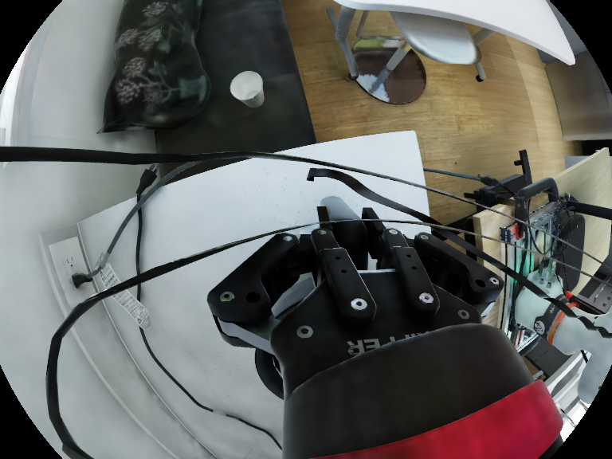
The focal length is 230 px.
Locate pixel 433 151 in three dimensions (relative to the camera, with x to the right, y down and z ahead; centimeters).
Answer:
(75.4, -45.8, 116.3)

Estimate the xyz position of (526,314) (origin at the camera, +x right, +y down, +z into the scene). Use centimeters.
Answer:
(58.1, 22.4, 37.9)

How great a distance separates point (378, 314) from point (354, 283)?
15mm

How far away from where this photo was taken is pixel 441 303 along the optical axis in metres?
0.077

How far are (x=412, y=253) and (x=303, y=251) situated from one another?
2.13 inches

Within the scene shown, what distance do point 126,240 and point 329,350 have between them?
15.82 inches

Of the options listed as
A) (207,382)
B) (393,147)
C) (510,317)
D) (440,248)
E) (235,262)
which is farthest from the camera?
(510,317)

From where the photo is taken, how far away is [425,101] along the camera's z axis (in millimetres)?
1103

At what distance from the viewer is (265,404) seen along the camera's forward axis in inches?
14.96

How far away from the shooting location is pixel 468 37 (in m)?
0.529

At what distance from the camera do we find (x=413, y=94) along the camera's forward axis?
3.552ft

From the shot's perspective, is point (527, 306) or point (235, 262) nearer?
point (235, 262)

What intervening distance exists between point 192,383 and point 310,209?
436 millimetres

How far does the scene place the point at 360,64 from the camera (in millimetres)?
1051

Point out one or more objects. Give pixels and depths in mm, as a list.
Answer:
- white cup (247, 93): 607 mm

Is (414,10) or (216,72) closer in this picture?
(414,10)

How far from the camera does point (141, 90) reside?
1.318ft

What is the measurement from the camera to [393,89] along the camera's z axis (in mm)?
1080
